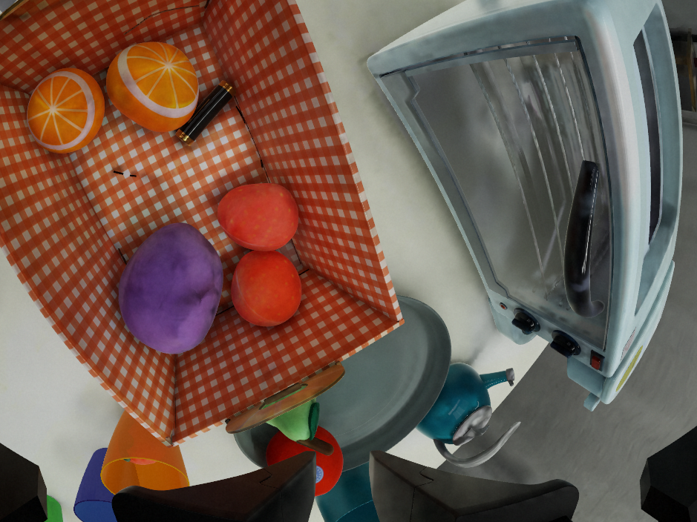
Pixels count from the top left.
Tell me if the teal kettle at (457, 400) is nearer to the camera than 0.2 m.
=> Nope.
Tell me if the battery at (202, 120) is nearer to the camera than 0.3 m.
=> Yep.
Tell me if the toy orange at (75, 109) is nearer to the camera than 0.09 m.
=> Nope.
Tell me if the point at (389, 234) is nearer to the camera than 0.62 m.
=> Yep.
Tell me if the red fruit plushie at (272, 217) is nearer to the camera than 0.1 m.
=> Nope.
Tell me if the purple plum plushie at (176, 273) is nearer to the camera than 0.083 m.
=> Nope.
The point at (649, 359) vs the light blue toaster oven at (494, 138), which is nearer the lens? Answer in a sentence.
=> Between the point at (649, 359) and the light blue toaster oven at (494, 138), the one closer to the camera is the light blue toaster oven at (494, 138).
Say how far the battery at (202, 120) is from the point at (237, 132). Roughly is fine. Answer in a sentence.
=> Taking depth into account, the battery at (202, 120) and the point at (237, 132) are 0.03 m apart.
